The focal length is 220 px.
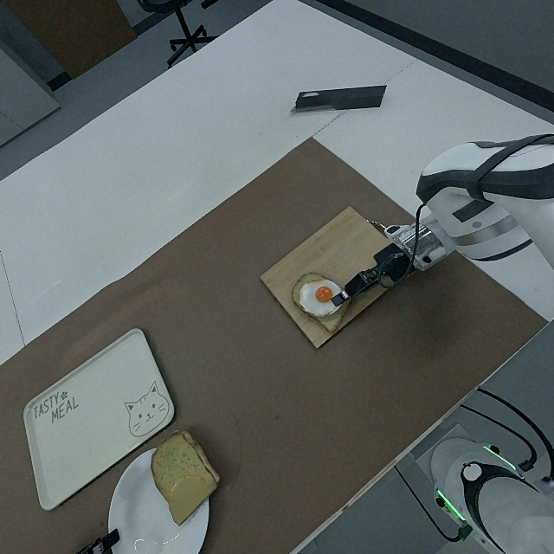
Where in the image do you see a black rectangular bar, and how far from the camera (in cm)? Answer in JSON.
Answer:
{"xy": [376, 95], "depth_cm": 72.7}

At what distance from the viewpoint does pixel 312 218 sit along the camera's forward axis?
66.2cm

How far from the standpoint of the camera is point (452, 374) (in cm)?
48.6

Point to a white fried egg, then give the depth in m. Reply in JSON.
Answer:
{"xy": [318, 293], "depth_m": 0.522}

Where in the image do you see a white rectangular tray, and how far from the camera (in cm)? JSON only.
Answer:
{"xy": [126, 402], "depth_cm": 57.8}

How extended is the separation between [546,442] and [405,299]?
1.458ft

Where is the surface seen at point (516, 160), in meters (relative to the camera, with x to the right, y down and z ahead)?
(0.224, -0.109, 0.209)

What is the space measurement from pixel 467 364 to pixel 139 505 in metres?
0.786

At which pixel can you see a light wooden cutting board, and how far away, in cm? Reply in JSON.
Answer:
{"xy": [347, 235], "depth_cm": 61.2}

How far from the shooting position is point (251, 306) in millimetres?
610

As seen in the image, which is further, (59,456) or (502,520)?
(59,456)

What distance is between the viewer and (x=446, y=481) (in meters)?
0.483

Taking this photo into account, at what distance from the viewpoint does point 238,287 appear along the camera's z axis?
633 millimetres

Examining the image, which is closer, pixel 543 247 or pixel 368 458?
pixel 543 247

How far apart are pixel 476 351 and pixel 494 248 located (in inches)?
11.72

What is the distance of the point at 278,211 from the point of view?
689mm

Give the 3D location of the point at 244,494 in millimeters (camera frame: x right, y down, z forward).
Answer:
(-70, 467, 479)

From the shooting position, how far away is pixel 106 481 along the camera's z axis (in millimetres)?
531

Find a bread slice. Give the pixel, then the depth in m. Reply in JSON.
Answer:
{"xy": [188, 489], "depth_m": 0.463}

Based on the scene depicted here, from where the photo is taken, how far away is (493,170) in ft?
0.737

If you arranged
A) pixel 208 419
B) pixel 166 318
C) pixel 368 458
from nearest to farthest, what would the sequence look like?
pixel 368 458, pixel 208 419, pixel 166 318

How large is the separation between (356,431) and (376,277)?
1.107ft
